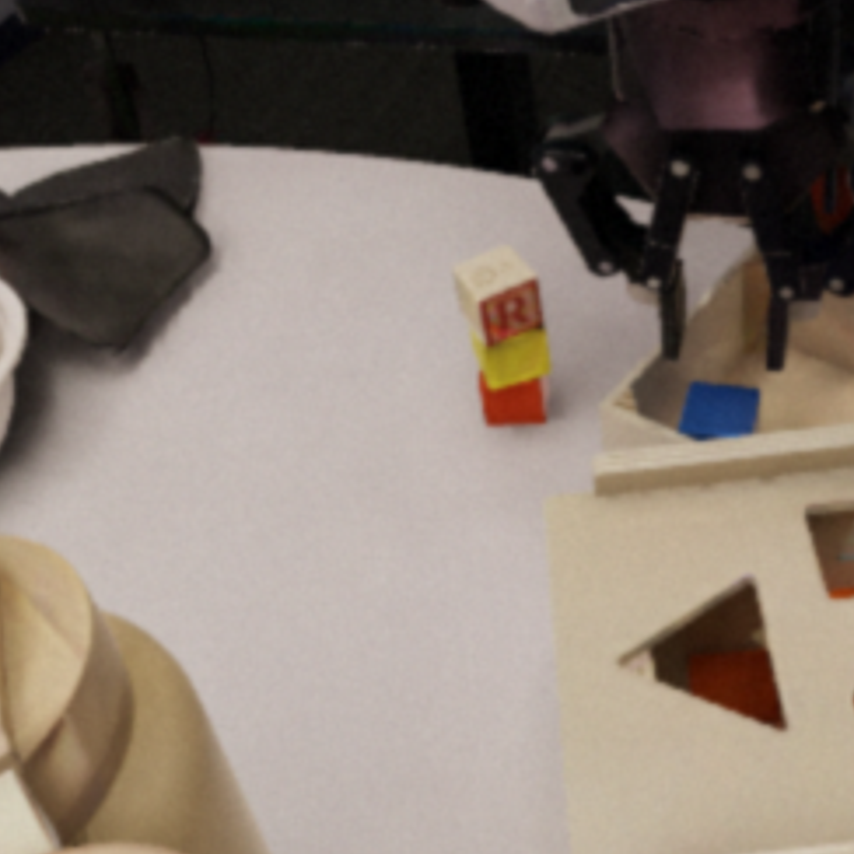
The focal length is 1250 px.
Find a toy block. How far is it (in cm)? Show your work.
Position in the image: (505, 288)
Edges: (482, 255), (514, 335)
Size in pixels = sqrt((514 - 482)^2 + (335 - 255)^2) = 86 px
Actual size ≈ 3.9 cm
Depth = focal length * actual size / size in pixels = 1250 * 3.9 / 86 = 56.7 cm
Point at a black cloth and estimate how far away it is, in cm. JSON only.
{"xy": [78, 225], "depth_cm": 68.7}
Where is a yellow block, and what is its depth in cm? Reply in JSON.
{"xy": [533, 355], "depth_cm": 57.3}
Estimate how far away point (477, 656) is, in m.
0.500
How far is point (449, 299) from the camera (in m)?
0.681
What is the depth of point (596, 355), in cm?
63.3
